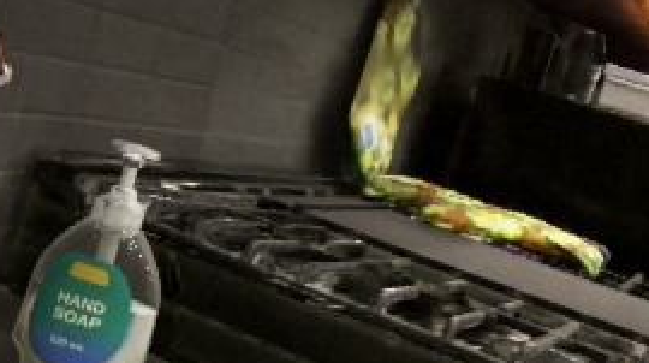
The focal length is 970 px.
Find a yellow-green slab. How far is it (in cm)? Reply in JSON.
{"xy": [405, 13], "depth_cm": 133.4}
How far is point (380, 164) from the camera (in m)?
1.32
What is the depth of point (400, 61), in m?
1.33
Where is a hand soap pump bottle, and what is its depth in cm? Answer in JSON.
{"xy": [99, 306], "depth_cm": 59.6}
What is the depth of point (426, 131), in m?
1.55
